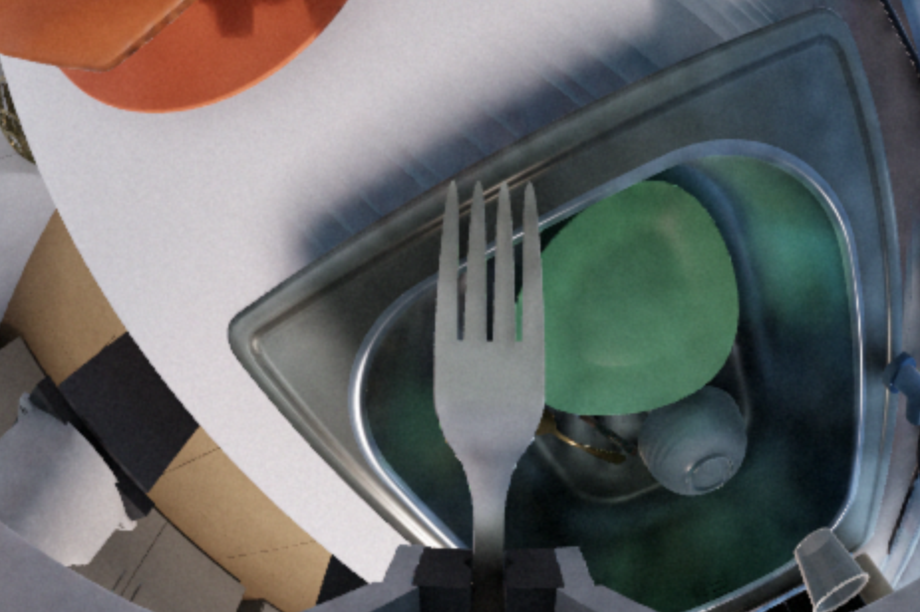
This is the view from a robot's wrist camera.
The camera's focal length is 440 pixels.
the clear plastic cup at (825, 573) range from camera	0.266 m
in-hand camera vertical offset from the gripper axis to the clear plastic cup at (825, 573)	0.193 m down
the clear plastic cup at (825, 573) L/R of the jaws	Right
